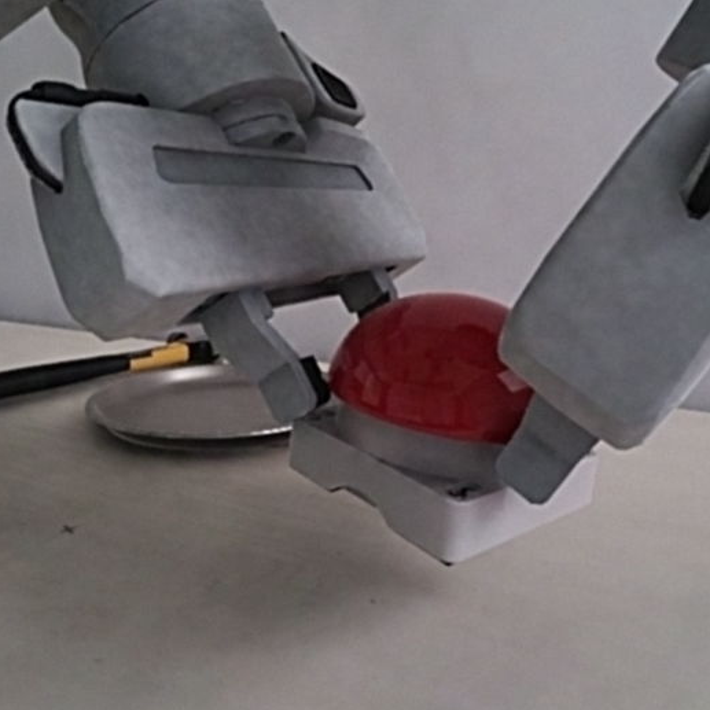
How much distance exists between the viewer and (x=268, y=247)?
0.830 ft

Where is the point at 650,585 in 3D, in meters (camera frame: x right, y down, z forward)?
(0.122, 0.093, 0.315)

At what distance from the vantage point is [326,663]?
262 mm

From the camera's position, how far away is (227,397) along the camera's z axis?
593 mm

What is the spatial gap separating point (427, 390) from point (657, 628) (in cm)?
14.1

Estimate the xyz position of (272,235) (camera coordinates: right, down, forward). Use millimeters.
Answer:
(-31, -46, 259)

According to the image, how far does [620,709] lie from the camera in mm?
242

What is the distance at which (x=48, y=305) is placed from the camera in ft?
3.031

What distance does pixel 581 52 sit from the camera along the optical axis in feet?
1.805

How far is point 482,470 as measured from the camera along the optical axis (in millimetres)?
233

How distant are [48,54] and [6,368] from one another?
424mm

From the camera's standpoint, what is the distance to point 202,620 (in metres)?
0.286

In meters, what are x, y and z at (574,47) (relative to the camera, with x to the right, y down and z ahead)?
(0.177, -0.252, 0.552)

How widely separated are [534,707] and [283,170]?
0.213m

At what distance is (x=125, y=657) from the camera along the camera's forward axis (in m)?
0.264
